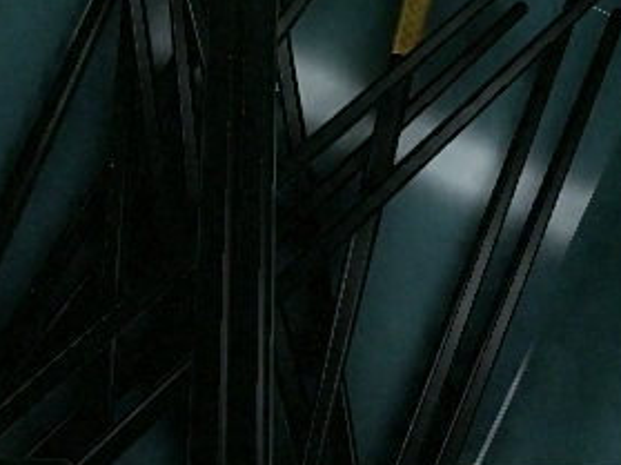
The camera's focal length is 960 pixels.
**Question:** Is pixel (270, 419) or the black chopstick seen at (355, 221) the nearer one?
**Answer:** pixel (270, 419)

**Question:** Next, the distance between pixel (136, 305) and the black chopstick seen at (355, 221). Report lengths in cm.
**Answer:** 6.1

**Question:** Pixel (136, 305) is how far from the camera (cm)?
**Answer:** 25.0

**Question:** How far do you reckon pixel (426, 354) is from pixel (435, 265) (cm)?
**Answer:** 2.6

